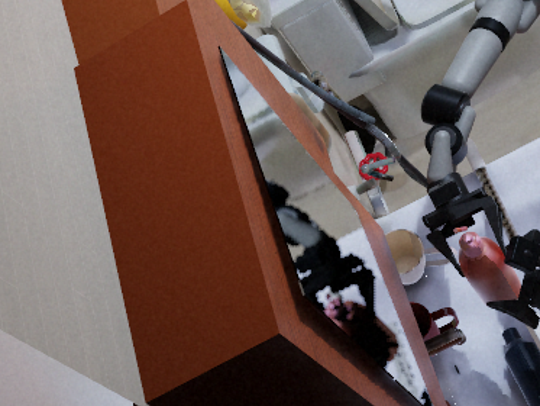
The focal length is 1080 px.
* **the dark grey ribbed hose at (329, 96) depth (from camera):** 1.66 m
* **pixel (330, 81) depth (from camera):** 2.63 m
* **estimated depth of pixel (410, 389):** 1.21 m
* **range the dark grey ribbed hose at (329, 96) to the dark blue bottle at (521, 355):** 0.55 m
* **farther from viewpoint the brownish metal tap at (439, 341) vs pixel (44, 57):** the brownish metal tap at (439, 341)
